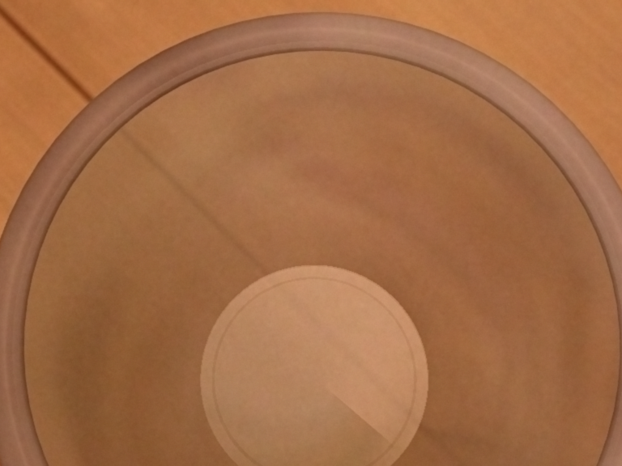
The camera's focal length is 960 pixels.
| pixel column 554, row 26 range from camera | 11 inches |
| camera-to-pixel column 615, row 162 distance | 11 inches |
| pixel column 131, row 9 range from camera | 11 inches |
| 3D distance between pixel column 554, row 26 and pixel column 131, row 9 | 5 inches |
| distance from camera to pixel column 46, row 102 | 11 inches |
